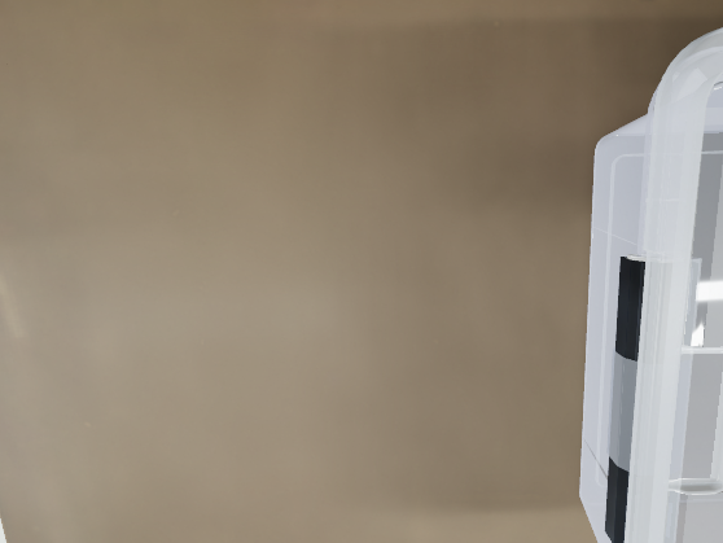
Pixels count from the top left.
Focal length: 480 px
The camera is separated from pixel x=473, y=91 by 39.1 centimeters.
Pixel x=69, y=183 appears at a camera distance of 43.4 centimeters.
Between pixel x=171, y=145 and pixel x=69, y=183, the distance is 9.3 centimeters.
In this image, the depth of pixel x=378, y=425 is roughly 44.4 centimeters.
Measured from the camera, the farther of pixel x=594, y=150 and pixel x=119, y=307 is pixel x=119, y=307.
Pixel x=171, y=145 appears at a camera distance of 42.1 centimeters.
